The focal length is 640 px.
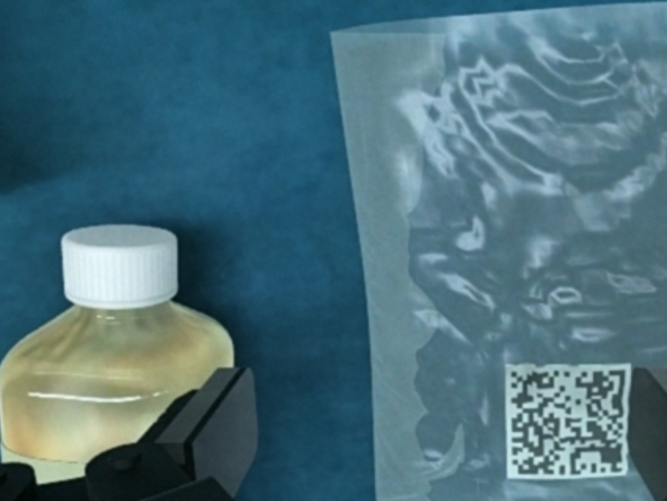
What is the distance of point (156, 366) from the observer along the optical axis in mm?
196

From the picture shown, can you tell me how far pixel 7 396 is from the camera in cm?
19.7

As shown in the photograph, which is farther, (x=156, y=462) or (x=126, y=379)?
(x=126, y=379)

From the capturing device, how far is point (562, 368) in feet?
0.593

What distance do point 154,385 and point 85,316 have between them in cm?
3.3

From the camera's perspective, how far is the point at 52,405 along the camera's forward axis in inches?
7.60

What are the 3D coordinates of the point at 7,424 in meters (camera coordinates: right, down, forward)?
(-0.095, 0.052, 0.200)

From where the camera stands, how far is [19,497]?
9.8cm

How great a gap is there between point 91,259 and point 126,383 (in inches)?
1.48

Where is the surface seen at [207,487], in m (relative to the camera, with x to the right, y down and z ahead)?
(-0.016, 0.032, 0.087)

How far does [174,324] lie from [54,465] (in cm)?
5.2

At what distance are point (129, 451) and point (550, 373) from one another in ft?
0.402

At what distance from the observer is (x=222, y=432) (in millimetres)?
127

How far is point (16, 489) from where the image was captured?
0.100m

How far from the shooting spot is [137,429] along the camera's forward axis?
0.192 meters

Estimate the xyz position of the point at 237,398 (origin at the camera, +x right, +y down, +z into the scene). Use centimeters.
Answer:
(-2.0, 3.1, 13.7)

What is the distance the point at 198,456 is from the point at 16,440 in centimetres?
11.1

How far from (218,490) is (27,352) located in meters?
0.137

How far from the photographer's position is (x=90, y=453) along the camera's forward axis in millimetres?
195
